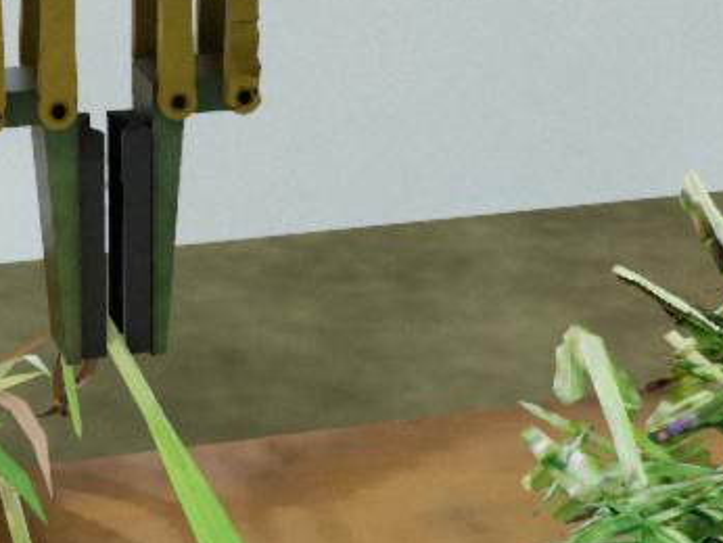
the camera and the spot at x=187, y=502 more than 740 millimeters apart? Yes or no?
No.
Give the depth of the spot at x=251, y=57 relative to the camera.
410 millimeters.
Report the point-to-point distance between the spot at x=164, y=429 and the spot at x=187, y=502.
32 millimeters.
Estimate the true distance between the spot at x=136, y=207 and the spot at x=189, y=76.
41 millimeters.
